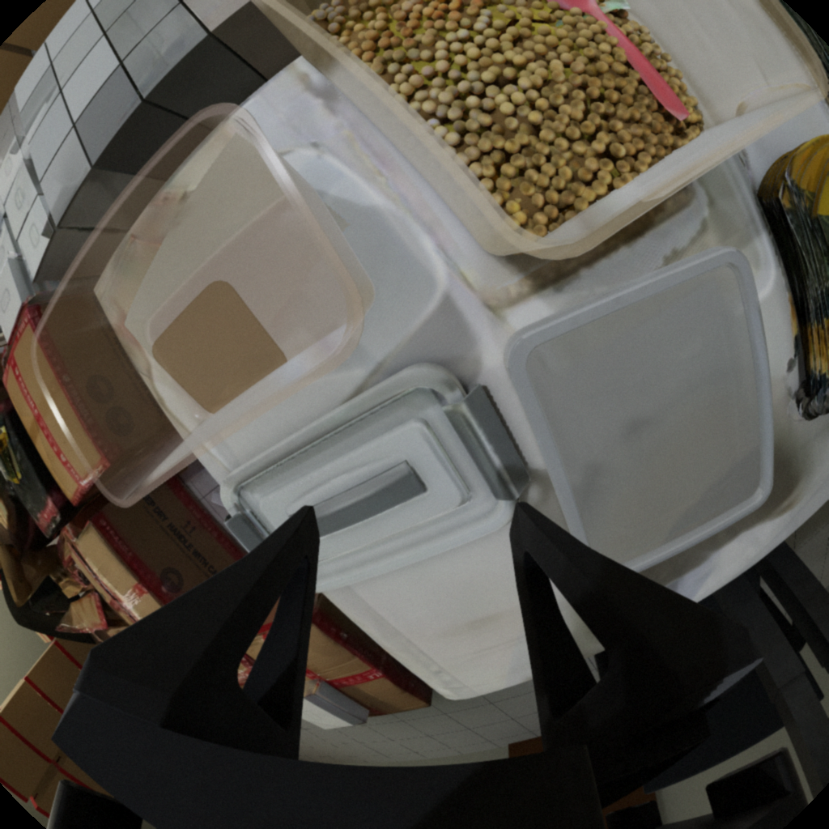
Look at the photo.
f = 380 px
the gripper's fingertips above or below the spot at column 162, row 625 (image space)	above
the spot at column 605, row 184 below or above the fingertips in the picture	above
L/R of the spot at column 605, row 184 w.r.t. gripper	right
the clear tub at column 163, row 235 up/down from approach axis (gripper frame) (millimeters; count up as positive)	91
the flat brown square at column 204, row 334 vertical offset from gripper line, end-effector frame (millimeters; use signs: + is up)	5
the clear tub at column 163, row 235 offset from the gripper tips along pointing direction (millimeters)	144
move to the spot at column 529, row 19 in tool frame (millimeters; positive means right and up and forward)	(71, 222, 143)
